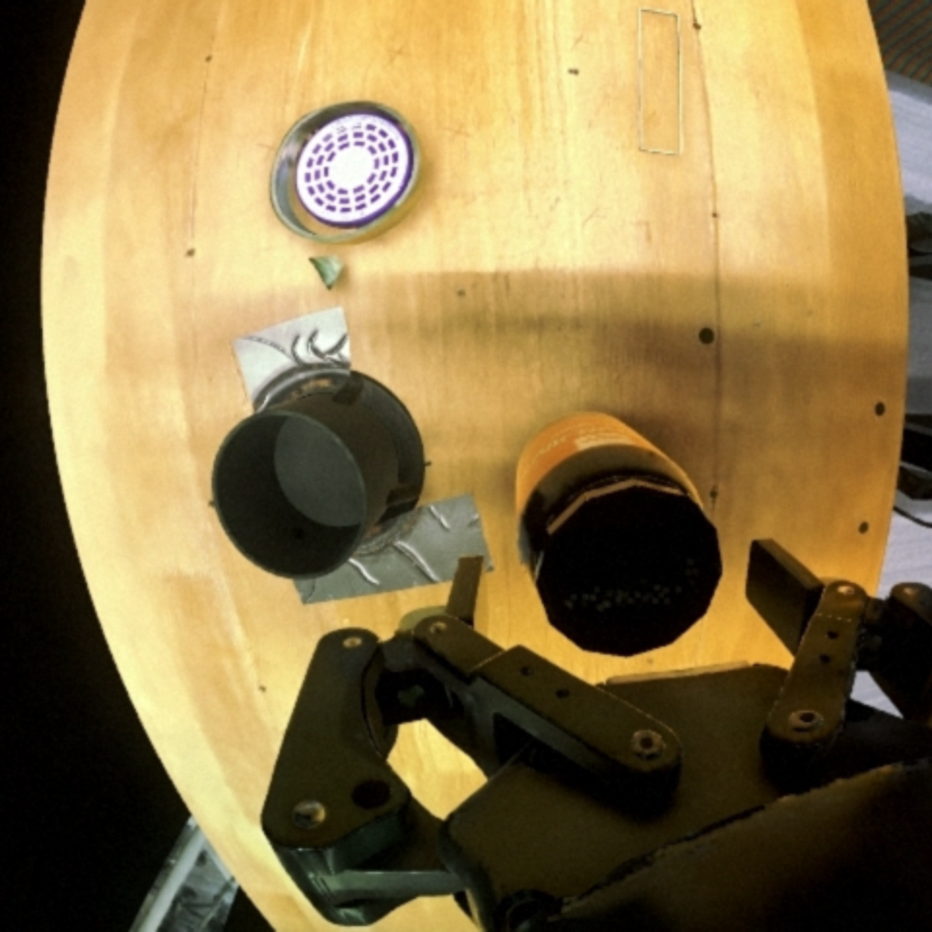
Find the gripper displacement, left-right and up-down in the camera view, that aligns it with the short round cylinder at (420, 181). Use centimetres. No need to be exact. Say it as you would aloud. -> Eight centimetres left and fifteen centimetres up.
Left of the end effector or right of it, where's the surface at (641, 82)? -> Right.
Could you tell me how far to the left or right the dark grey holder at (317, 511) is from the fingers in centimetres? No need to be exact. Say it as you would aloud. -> Fifteen centimetres left.
